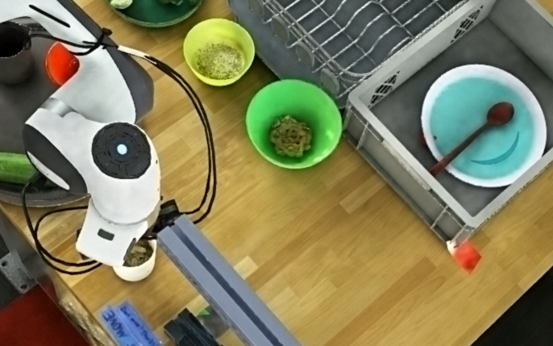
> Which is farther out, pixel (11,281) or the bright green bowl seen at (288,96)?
pixel (11,281)
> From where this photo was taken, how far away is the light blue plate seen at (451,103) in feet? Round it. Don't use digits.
five feet
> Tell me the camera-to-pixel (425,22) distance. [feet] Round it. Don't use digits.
six feet
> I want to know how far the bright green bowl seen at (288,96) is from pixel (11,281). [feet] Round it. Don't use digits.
three feet
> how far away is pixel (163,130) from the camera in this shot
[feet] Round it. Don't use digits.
five feet
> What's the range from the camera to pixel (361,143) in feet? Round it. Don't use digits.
five feet
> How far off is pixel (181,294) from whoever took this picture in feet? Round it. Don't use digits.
five feet
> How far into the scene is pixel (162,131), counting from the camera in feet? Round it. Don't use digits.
five feet
